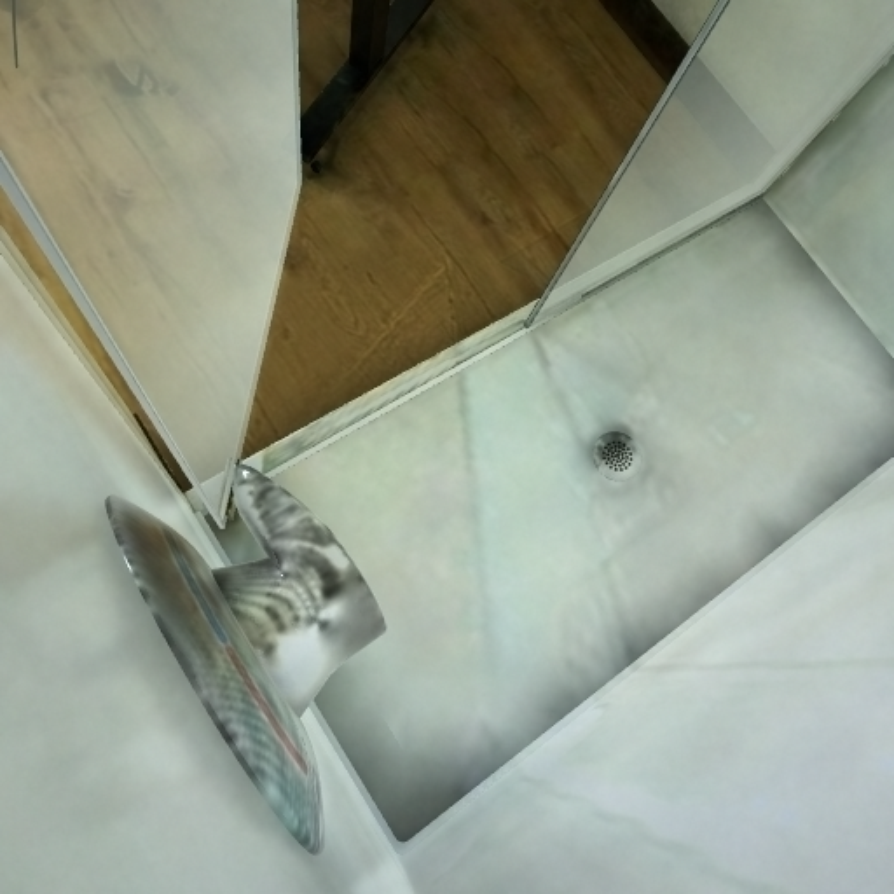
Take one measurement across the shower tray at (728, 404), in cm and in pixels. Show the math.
Actual size ≈ 67.4 cm
Edges: (463, 368), (671, 631)
Size in the image = √((671 - 463)² + (631 - 368)²) = 335 px
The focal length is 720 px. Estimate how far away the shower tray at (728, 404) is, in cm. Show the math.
Distance = focal length × actual size / size in the image = 720 × 67.4 / 335 = 144.9 cm
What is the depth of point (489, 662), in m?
1.337
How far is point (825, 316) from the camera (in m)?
1.715
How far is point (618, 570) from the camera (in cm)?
143.5
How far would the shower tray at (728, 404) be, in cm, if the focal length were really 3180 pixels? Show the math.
Distance = focal length × actual size / size in the image = 3180 × 67.4 / 335 = 639.8 cm
